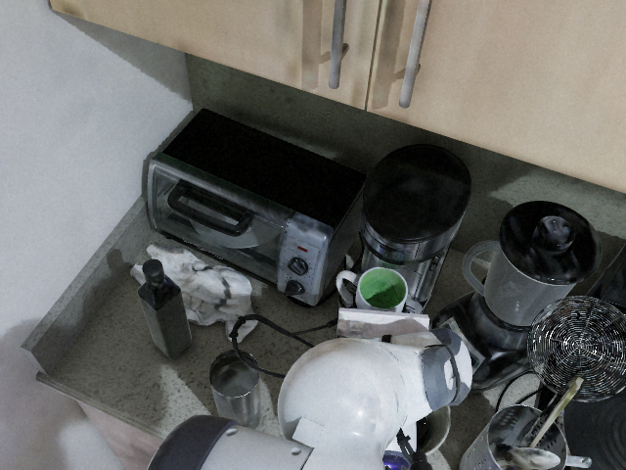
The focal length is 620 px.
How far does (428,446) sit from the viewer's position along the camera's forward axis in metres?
1.05

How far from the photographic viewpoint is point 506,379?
1155mm

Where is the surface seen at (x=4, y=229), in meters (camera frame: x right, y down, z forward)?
(-0.456, -0.008, 0.921)

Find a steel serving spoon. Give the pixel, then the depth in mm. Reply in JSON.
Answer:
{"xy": [537, 459], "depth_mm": 897}

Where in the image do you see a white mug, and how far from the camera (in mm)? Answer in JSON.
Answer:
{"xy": [383, 296], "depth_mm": 1135}

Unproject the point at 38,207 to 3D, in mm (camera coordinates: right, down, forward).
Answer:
(-430, -44, 977)

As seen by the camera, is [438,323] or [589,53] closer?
[589,53]

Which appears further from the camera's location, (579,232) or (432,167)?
(432,167)

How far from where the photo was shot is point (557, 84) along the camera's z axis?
2.020 feet

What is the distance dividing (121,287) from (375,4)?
2.757 ft

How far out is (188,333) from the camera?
115.1cm

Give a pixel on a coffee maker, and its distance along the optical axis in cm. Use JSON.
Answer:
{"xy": [407, 209], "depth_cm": 99.5}

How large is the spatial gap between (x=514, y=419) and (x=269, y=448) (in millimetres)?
679

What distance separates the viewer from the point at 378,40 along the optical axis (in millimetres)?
662

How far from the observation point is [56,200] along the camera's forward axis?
1013 millimetres

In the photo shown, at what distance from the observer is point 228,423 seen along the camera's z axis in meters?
0.46

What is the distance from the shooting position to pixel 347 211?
1148 mm

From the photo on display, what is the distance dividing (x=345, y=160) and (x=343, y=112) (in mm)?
126

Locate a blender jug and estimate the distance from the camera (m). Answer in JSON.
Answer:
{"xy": [506, 305], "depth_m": 1.014}

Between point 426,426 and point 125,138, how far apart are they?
2.447ft

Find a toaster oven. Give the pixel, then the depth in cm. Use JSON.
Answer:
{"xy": [253, 207], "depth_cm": 112.6}

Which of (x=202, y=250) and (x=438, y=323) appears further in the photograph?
(x=202, y=250)
